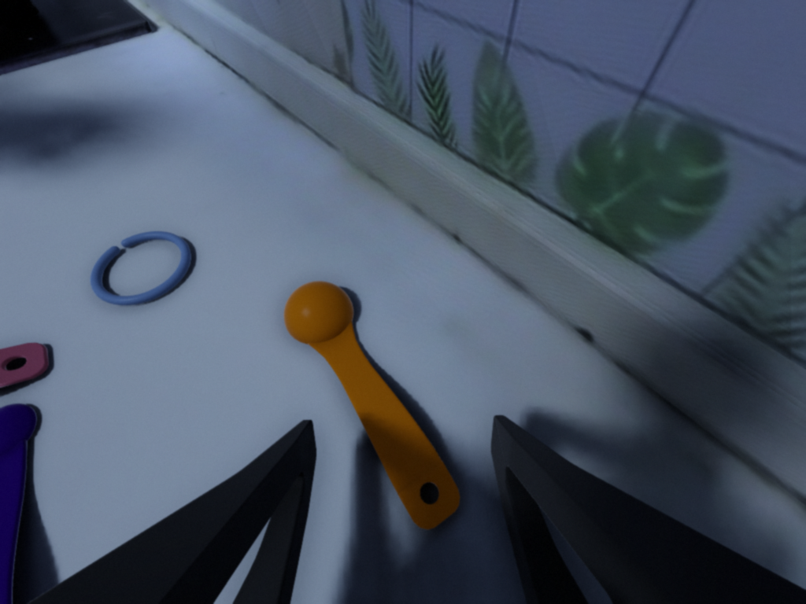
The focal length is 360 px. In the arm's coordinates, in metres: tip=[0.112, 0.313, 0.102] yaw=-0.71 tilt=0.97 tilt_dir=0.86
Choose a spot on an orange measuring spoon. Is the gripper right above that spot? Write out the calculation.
Orange measuring spoon: at (329, 327)
Going straight down, the gripper lands at: (403, 443)
Gap right in the image ≈ -0.030 m
Gap up in the image ≈ 0.047 m
Image right, in the arm's axes = (cos(yaw), sin(yaw)) = (cos(-0.71), sin(-0.71)) = (0.758, -0.652)
Image up, in the arm's axes = (-sin(yaw), cos(yaw)) = (0.652, 0.758)
Move = gap right × image right + gap up × image up = -0.030 × (0.758, -0.652) + 0.047 × (0.652, 0.758) = (0.008, 0.055) m
Target = tip + move = (0.112, 0.313) + (0.008, 0.055) = (0.120, 0.368) m
Distance to move = √(0.008² + 0.055²) = 0.056 m
Lined up (within 0.02 m)? 0.056 ≥ 0.02, so no
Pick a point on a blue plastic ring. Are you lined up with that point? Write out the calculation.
Blue plastic ring: at (184, 251)
Going straight down, the gripper lands at: (403, 443)
Gap right in the image ≈ -0.106 m
Gap up in the image ≈ 0.095 m
Image right, in the arm's axes = (cos(yaw), sin(yaw)) = (cos(-0.71), sin(-0.71)) = (0.758, -0.652)
Image up, in the arm's axes = (-sin(yaw), cos(yaw)) = (0.652, 0.758)
Move = gap right × image right + gap up × image up = -0.106 × (0.758, -0.652) + 0.095 × (0.652, 0.758) = (-0.018, 0.141) m
Target = tip + move = (0.112, 0.313) + (-0.018, 0.141) = (0.094, 0.454) m
Distance to move = √((-0.018)² + 0.141²) = 0.142 m
Lined up (within 0.02 m)? 0.142 ≥ 0.02, so no
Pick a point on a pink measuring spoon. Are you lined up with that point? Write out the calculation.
Pink measuring spoon: at (33, 355)
Going straight down, the gripper lands at: (403, 443)
Gap right in the image ≈ -0.152 m
Gap up in the image ≈ 0.039 m
Image right, in the arm's axes = (cos(yaw), sin(yaw)) = (cos(-0.71), sin(-0.71)) = (0.758, -0.652)
Image up, in the arm's axes = (-sin(yaw), cos(yaw)) = (0.652, 0.758)
Move = gap right × image right + gap up × image up = -0.152 × (0.758, -0.652) + 0.039 × (0.652, 0.758) = (-0.090, 0.129) m
Target = tip + move = (0.112, 0.313) + (-0.090, 0.129) = (0.022, 0.442) m
Distance to move = √((-0.090)² + 0.129²) = 0.157 m
Lined up (within 0.02 m)? 0.157 ≥ 0.02, so no
